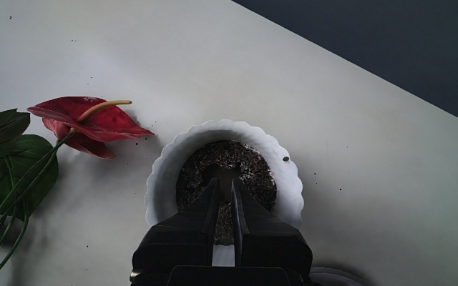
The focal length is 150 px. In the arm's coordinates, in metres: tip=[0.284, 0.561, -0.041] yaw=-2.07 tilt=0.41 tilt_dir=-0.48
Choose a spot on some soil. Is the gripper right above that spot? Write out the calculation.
Soil: pixel (222, 164)
Where the gripper would land: (226, 180)
Error right in the image ≈ -0.003 m
Error up in the image ≈ 0.019 m
Image right, in the arm's axes = (cos(yaw), sin(yaw)) = (cos(-2.07), sin(-2.07)) = (-0.479, -0.878)
Image up, in the arm's axes = (-sin(yaw), cos(yaw)) = (0.878, -0.479)
Move = error right × image right + error up × image up = -0.003 × (-0.479, -0.878) + 0.019 × (0.878, -0.479) = (0.018, -0.006) m
Goal = tip + move = (0.284, 0.561) + (0.018, -0.006) = (0.302, 0.555) m
Distance to move = √(0.018² + (-0.006)²) = 0.019 m
Lined up (within 0.02 m)? 0.019 < 0.02, so yes
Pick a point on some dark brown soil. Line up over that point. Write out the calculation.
Dark brown soil: pixel (180, 181)
Where the gripper would land: (226, 180)
Error right in the image ≈ -0.046 m
Error up in the image ≈ 0.000 m
Image right, in the arm's axes = (cos(yaw), sin(yaw)) = (cos(-2.07), sin(-2.07)) = (-0.479, -0.878)
Image up, in the arm's axes = (-sin(yaw), cos(yaw)) = (0.878, -0.479)
Move = error right × image right + error up × image up = -0.046 × (-0.479, -0.878) + 0.000 × (0.878, -0.479) = (0.022, 0.040) m
Goal = tip + move = (0.284, 0.561) + (0.022, 0.040) = (0.306, 0.601) m
Distance to move = √(0.022² + 0.040²) = 0.046 m
Already lined up (within 0.02 m)? 0.046 ≥ 0.02, so no
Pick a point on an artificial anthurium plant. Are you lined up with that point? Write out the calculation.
Artificial anthurium plant: pixel (18, 173)
Where the gripper would land: (226, 180)
Error right in the image ≈ -0.245 m
Error up in the image ≈ -0.002 m
Image right, in the arm's axes = (cos(yaw), sin(yaw)) = (cos(-2.07), sin(-2.07)) = (-0.479, -0.878)
Image up, in the arm's axes = (-sin(yaw), cos(yaw)) = (0.878, -0.479)
Move = error right × image right + error up × image up = -0.245 × (-0.479, -0.878) + (-0.002) × (0.878, -0.479) = (0.116, 0.216) m
Goal = tip + move = (0.284, 0.561) + (0.116, 0.216) = (0.400, 0.777) m
Distance to move = √(0.116² + 0.216²) = 0.245 m
Lined up (within 0.02 m)? 0.245 ≥ 0.02, so no
